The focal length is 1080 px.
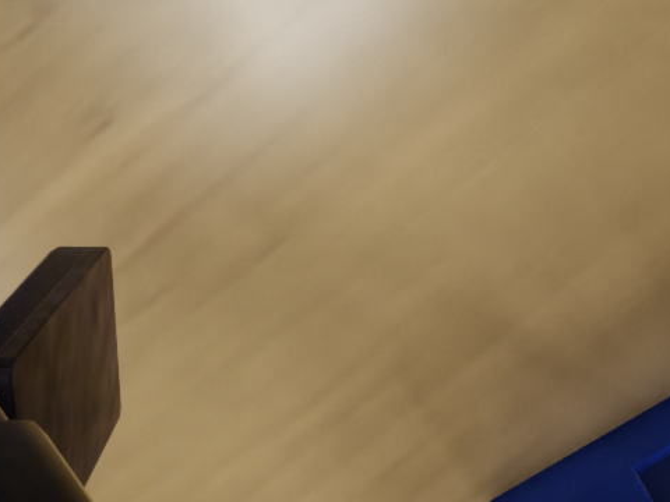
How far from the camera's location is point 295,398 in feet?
0.769

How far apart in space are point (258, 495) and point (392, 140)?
8.5 cm

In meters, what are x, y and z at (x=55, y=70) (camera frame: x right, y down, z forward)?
(-0.057, -0.037, 0.219)

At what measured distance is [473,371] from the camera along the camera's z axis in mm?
232

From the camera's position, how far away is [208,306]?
230 mm

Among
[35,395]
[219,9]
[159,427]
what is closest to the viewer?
[35,395]

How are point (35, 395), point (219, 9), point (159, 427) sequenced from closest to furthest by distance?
point (35, 395), point (219, 9), point (159, 427)

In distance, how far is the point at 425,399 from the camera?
234 mm

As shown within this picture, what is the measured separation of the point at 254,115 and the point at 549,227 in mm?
66

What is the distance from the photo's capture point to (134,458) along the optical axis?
0.782ft

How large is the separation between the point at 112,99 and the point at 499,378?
0.101 m

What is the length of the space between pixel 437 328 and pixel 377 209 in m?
0.029

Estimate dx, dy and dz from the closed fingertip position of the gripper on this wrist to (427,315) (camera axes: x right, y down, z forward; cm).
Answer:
(1.1, 0.6, 9.4)

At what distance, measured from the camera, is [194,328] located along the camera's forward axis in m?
0.231

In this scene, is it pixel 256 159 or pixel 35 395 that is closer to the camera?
pixel 35 395

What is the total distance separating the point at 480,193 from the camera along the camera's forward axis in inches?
8.79

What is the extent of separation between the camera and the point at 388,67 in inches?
8.57

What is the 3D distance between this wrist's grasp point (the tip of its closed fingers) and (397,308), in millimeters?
94

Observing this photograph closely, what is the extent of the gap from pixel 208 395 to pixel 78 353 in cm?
12.4

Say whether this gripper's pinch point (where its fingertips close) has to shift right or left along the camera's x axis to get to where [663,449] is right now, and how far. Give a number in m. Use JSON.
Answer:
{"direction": "right", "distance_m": 0.057}

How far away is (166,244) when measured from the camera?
0.745ft

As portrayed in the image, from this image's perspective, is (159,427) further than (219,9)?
Yes

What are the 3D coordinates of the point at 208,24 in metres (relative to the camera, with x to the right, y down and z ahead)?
(-0.025, -0.045, 0.216)

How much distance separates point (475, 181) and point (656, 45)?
4.6 cm

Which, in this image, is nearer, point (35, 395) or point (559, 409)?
point (35, 395)

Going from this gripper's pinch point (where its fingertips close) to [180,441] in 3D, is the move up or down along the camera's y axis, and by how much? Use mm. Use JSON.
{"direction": "down", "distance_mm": 34}

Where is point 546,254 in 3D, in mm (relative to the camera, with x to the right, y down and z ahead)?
(45, 1, 226)
